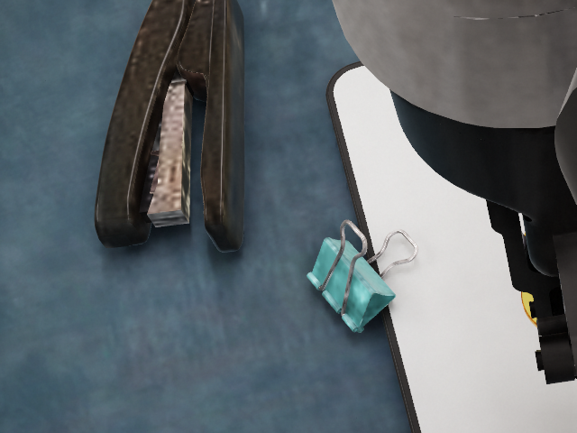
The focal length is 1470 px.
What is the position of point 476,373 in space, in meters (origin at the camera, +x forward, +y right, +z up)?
(0.530, 0.068, -0.056)

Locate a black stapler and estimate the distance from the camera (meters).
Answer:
(183, 69), 0.598 meters

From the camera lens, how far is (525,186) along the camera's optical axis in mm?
336

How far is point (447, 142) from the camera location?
332 mm

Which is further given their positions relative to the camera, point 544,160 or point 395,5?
point 544,160

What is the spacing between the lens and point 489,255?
0.551 metres

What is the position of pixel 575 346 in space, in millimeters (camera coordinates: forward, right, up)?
(357, 70, -32)

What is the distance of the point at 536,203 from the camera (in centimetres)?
34.2

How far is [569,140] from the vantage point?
0.578 ft

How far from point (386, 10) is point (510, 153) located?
0.190 feet

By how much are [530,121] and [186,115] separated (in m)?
0.313

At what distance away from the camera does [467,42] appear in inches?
10.93

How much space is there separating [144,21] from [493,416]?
222mm

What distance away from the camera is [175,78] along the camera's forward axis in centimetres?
60.5

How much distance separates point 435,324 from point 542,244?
7.47 inches

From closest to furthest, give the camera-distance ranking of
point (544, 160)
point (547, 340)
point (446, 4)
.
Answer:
point (446, 4) < point (544, 160) < point (547, 340)

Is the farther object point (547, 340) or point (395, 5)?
point (547, 340)

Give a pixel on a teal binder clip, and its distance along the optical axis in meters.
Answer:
[344,294], 0.546 meters

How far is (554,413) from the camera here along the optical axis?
0.516 metres
